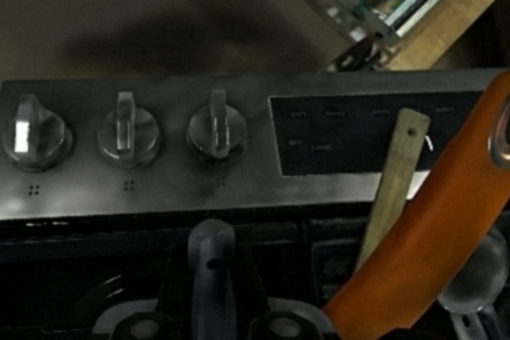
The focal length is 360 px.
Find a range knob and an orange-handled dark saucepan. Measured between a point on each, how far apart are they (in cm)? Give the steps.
Range knob: pixel (32, 151), depth ≈ 28.8 cm
Orange-handled dark saucepan: pixel (418, 244), depth ≈ 14.5 cm
Gap in the image plane ≈ 22.2 cm
Depth gap = 28.8 − 14.5 = 14.3 cm
Straight-line distance = √(gap in the image plane² + depth gap²) = √(22.2² + 14.3²) = 26.4 cm
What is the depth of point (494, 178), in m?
0.144
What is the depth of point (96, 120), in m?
0.331
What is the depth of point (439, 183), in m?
0.149
